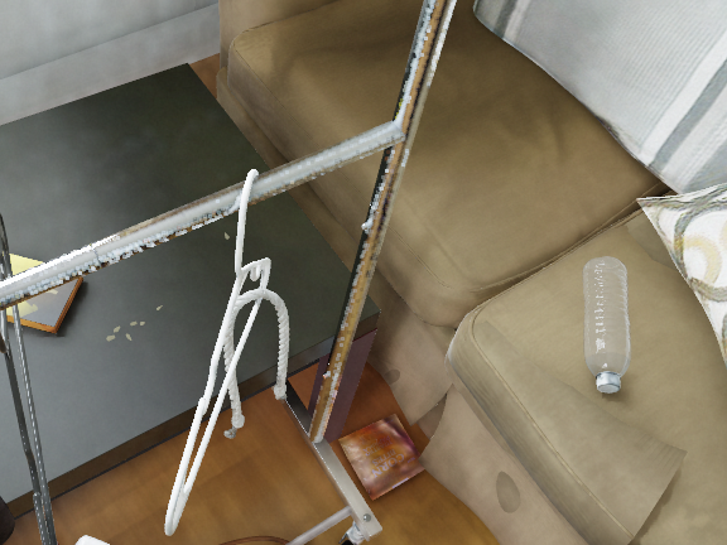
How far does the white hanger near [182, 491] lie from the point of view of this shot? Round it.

68 centimetres

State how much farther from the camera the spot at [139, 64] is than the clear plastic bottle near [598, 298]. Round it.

74 centimetres

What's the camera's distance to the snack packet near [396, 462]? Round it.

150 centimetres

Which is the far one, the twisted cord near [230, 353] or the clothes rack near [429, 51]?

the twisted cord

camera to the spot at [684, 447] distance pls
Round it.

113 centimetres

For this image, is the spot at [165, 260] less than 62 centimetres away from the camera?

no

